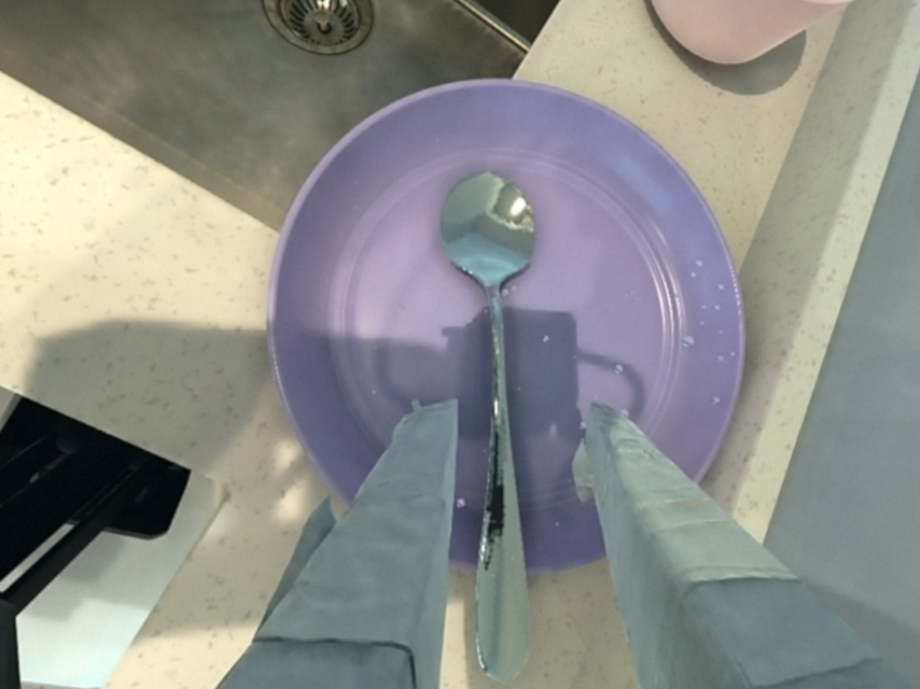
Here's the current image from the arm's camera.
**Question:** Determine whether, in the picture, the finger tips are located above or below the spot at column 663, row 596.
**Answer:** above

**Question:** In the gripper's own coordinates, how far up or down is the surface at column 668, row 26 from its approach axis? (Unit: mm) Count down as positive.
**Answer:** -164

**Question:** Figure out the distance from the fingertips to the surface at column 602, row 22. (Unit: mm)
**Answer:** 229

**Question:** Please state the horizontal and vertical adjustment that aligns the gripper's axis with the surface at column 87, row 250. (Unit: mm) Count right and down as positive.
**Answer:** -162, -50

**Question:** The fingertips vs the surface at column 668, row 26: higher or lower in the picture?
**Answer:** lower

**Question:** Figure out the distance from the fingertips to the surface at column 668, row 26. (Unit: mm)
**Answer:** 239

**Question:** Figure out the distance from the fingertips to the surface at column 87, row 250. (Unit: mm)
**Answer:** 174

